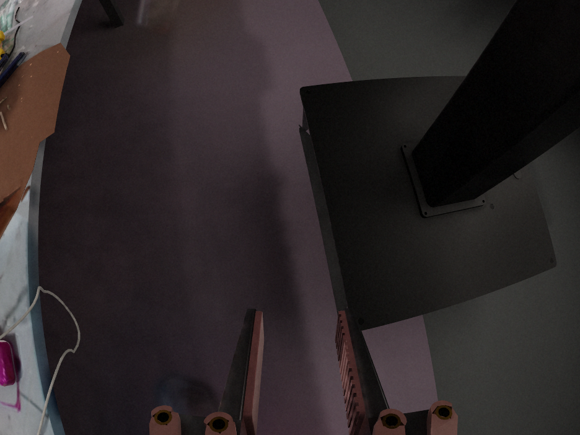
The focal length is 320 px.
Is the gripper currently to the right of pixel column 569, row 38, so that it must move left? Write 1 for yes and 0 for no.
0
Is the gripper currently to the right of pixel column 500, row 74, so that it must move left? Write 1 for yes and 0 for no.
0
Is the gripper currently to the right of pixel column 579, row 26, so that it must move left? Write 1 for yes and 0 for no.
0
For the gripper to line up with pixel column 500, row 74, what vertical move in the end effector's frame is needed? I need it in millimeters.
up 146 millimeters
